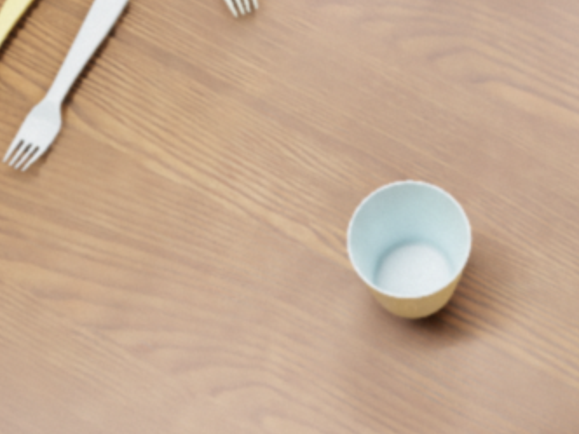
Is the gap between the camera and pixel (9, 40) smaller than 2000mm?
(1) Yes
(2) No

1

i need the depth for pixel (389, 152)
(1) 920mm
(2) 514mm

1

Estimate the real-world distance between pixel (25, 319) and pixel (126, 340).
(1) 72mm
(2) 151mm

1

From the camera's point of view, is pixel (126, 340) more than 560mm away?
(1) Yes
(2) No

1

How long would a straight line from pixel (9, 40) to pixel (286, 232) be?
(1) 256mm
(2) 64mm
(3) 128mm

1

